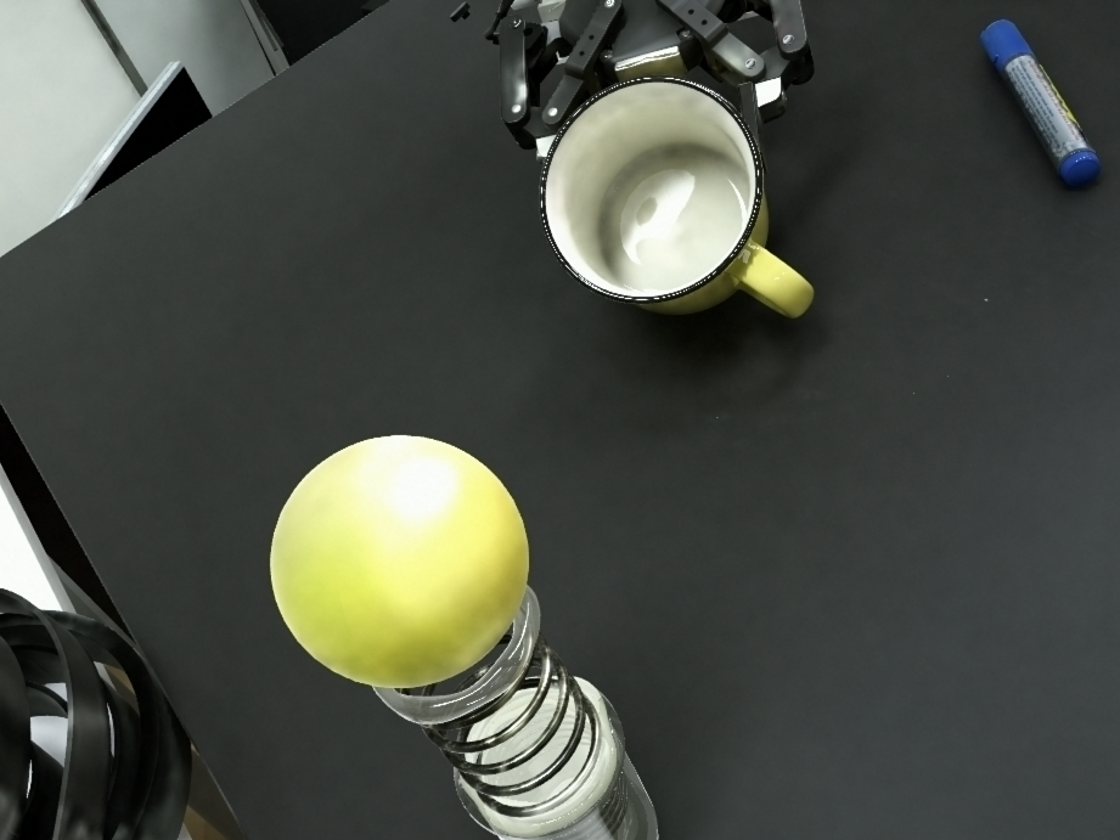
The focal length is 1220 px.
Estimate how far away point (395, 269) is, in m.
0.69
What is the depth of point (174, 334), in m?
0.72
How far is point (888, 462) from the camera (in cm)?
50.0
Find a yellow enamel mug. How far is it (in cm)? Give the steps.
Pixel: (673, 165)
Endpoints: (610, 85), (698, 312)
Apparent size = √((698 − 610)² + (312 − 85)²) = 243 px
Physical size ≈ 10.9 cm
Depth = focal length × physical size ÷ apparent size = 1220 × 10.9 ÷ 243 = 54.7 cm
